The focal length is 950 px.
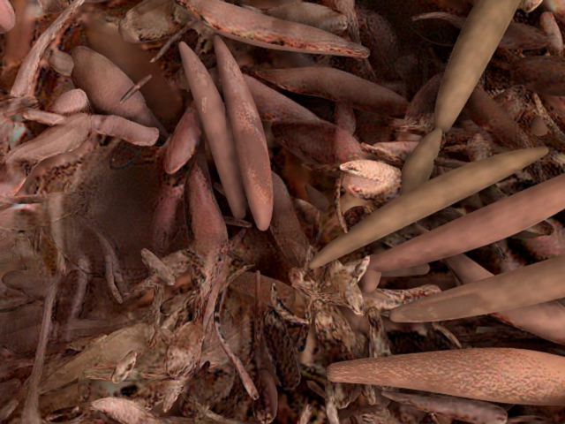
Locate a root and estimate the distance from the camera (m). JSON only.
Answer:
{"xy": [531, 379], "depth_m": 0.387}

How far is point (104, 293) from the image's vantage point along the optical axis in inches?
19.81

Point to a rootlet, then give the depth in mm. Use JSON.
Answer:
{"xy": [251, 388], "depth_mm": 415}

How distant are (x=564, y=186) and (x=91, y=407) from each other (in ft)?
0.75

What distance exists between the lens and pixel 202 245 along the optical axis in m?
0.46

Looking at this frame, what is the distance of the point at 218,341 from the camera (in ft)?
1.48

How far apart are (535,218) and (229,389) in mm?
162

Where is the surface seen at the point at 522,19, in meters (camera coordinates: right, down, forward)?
(0.133, -0.107, 0.527)

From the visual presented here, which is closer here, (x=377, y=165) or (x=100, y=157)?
(x=377, y=165)

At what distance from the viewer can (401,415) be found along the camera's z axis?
0.42 metres

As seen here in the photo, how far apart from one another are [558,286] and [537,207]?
0.113ft

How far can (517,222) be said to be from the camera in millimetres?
402

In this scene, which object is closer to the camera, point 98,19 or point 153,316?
point 153,316

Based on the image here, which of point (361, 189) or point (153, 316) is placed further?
point (153, 316)

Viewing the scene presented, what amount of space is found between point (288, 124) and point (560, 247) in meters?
0.15

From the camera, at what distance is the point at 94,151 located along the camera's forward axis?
0.52 m

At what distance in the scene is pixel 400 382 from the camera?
399 millimetres

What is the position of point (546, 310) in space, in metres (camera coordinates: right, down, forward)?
(0.112, 0.042, 0.404)

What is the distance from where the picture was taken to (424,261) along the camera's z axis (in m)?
0.41
